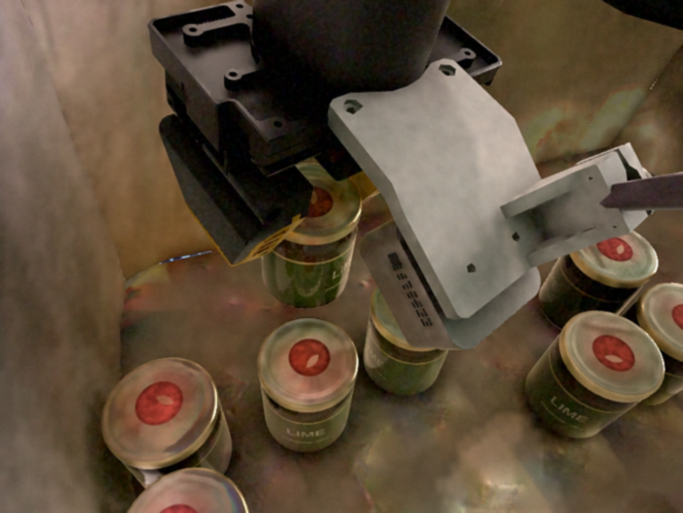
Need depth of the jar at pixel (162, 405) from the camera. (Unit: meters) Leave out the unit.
0.201
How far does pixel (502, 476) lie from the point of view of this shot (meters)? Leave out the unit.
0.251
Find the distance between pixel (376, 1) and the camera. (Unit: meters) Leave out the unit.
0.111
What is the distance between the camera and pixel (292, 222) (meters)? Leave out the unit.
0.159
